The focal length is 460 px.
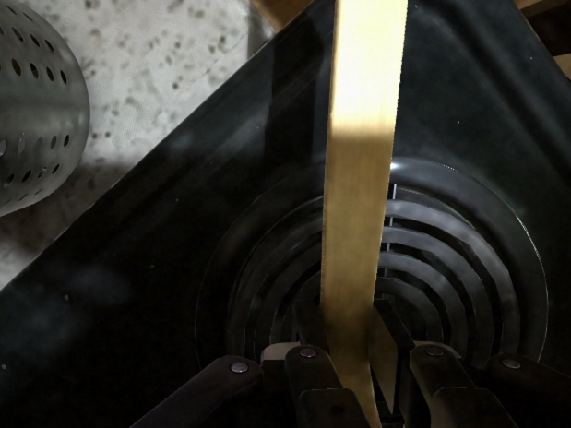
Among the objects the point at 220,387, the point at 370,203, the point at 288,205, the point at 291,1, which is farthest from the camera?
the point at 291,1

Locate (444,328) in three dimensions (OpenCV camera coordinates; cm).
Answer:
(9.5, 6.9, 27.7)

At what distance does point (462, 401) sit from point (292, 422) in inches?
1.68

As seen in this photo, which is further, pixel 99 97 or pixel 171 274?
pixel 99 97

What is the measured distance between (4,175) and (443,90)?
0.640 feet

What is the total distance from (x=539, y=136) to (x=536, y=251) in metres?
0.058

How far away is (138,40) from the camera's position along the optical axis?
249 millimetres

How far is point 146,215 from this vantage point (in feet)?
0.715

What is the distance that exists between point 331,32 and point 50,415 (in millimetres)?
241

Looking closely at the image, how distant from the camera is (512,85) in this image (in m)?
0.217

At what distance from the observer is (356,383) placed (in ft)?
0.539

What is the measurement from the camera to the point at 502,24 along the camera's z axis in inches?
8.17

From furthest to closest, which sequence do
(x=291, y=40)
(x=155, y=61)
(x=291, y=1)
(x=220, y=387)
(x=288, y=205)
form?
(x=291, y=1)
(x=155, y=61)
(x=288, y=205)
(x=291, y=40)
(x=220, y=387)

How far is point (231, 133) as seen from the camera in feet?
0.694

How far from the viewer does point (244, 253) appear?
228 millimetres

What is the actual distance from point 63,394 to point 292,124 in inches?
7.26

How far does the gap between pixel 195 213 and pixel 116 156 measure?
7.0cm

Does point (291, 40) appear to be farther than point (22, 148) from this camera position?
No

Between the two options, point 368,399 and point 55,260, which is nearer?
point 368,399

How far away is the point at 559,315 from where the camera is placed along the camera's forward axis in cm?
24.9

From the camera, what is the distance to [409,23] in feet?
0.702

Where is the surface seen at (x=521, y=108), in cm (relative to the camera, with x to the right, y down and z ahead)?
(11.4, -5.1, 22.2)

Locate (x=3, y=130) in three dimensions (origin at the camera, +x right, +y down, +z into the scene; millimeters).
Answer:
(-103, -30, 168)
